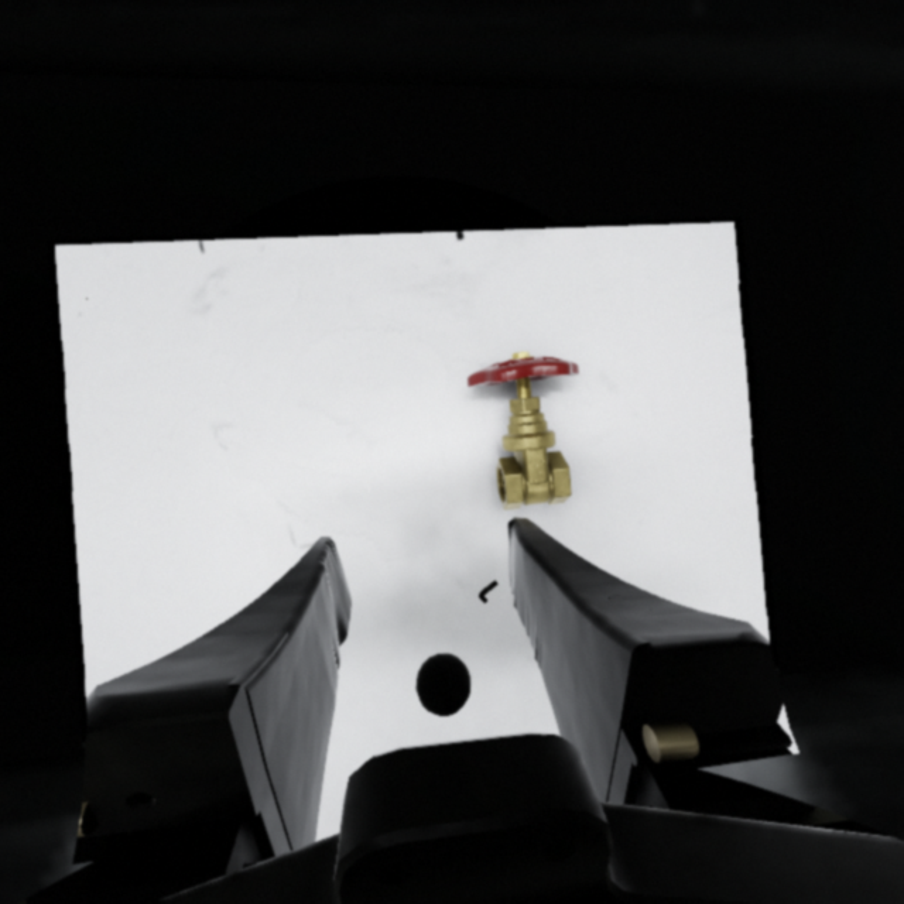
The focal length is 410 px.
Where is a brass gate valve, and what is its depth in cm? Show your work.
Pixel: (527, 442)
Edges: (523, 352), (523, 504)
Span in pixels = 504 − 352 = 152 px
True span ≈ 7.1 cm
Depth = focal length × true span ÷ span in pixels = 410 × 7.1 ÷ 152 = 19.2 cm
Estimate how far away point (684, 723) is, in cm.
6.0
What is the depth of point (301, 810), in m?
0.072
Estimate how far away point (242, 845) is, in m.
0.055
